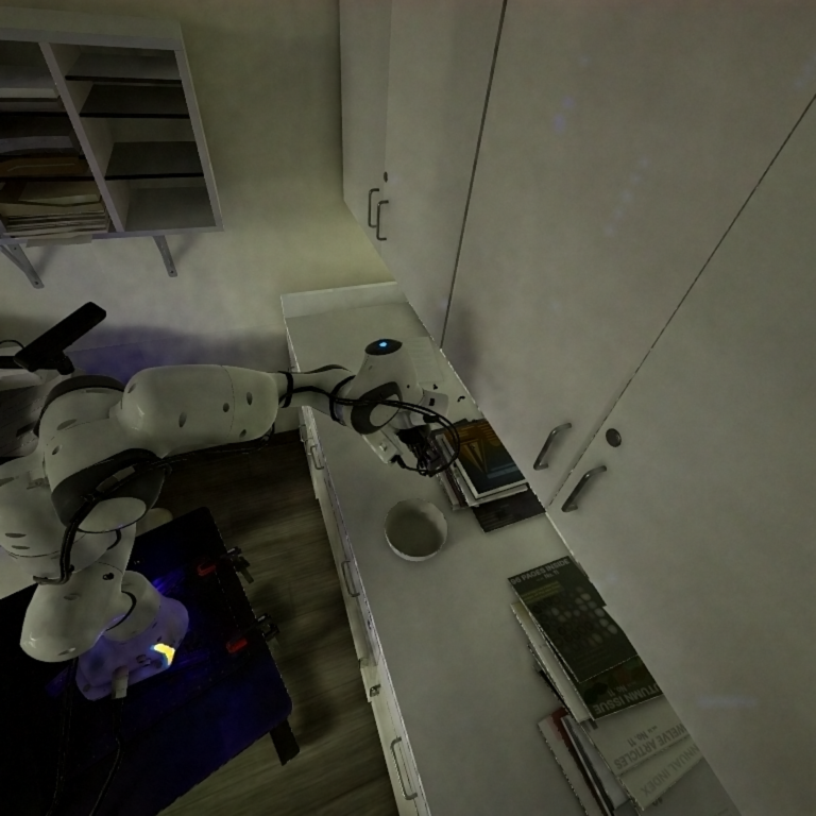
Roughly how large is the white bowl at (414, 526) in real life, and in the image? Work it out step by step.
Actual span ≈ 17.0 cm
Opposite edges: (392, 506), (437, 551)
Span in pixels = √((437 − 392)² + (551 − 506)²) = 64 px
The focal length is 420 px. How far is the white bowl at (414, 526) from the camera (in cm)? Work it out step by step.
Distance = focal length × actual span / span in pixels = 420 × 17.0 / 64 = 111.6 cm
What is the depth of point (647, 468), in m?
0.50
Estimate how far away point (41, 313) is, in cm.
148.6
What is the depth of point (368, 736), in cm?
154.3
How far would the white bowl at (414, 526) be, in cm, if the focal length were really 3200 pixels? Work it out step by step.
Distance = focal length × actual span / span in pixels = 3200 × 17.0 / 64 = 850.0 cm
